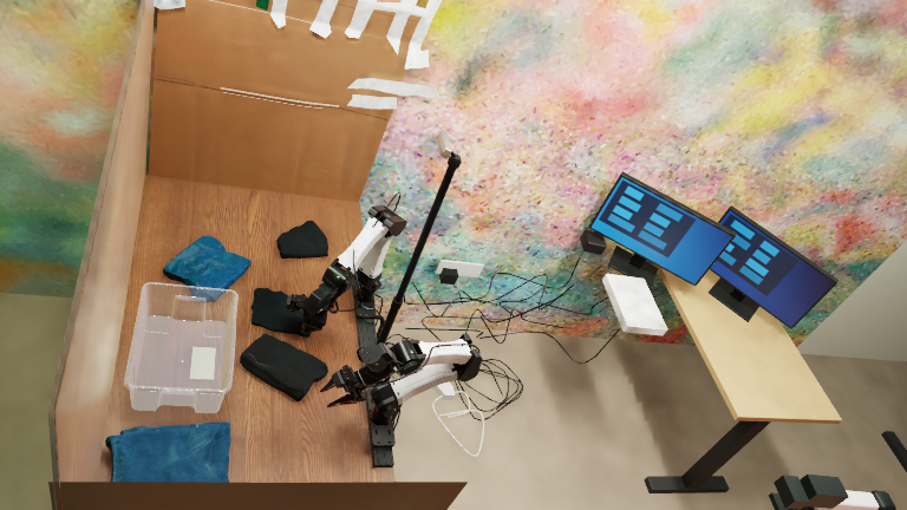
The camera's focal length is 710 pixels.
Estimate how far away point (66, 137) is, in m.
2.520
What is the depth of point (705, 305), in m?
3.246
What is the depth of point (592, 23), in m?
2.562
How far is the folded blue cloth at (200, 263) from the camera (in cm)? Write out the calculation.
Real size: about 20.3 cm
Opposite edges: (181, 251), (232, 283)
Size in pixels = sqrt((232 - 181)^2 + (283 - 251)^2) = 60 px
Depth = focal length * real size / size in pixels = 710 * 20.3 / 60 = 240.2 cm
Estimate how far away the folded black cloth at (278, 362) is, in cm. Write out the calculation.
Real size: about 23.4 cm
Opposite edges: (250, 345), (313, 383)
Size in pixels = sqrt((313 - 250)^2 + (383 - 345)^2) = 74 px
Depth = focal length * real size / size in pixels = 710 * 23.4 / 74 = 224.5 cm
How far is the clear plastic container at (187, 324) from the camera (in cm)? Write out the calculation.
Real size: about 37.7 cm
Opposite edges: (175, 405), (187, 285)
Size in pixels = sqrt((187 - 175)^2 + (405 - 285)^2) = 121 px
Depth = focal length * real size / size in pixels = 710 * 37.7 / 121 = 221.2 cm
